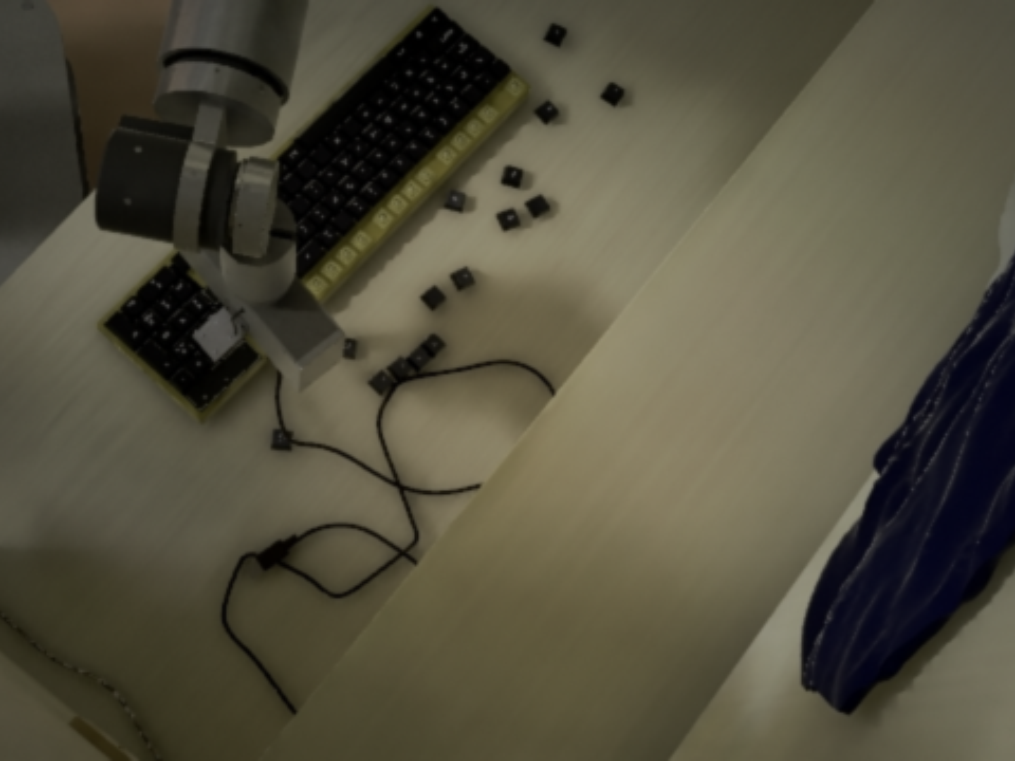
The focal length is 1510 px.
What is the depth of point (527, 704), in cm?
101.9
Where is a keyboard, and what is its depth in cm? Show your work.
Pixel: (407, 140)
Edges: (329, 99), (427, 196)
Size in the image = √((427 - 329)² + (196 - 99)²) = 138 px
Actual size ≈ 12.6 cm
Depth = focal length × actual size / size in the image = 1510 × 12.6 / 138 = 137.9 cm
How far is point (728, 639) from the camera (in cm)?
105.1
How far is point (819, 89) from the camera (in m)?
1.172
